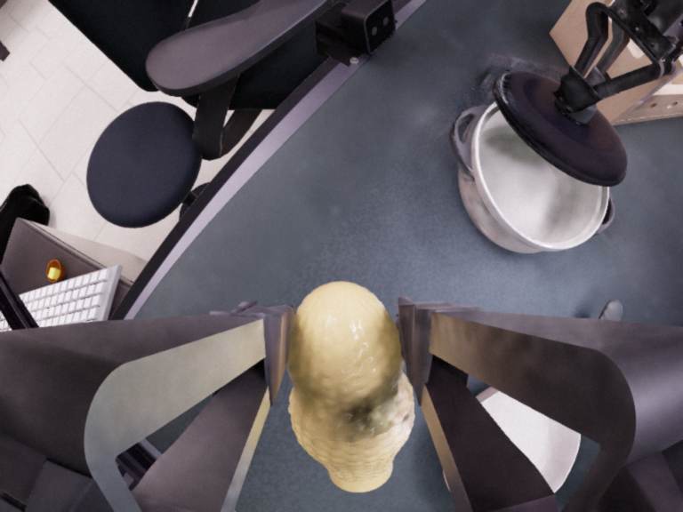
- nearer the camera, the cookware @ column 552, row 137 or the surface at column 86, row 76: The cookware @ column 552, row 137
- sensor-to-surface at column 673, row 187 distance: 0.28 metres
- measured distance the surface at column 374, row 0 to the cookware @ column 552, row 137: 0.19 metres
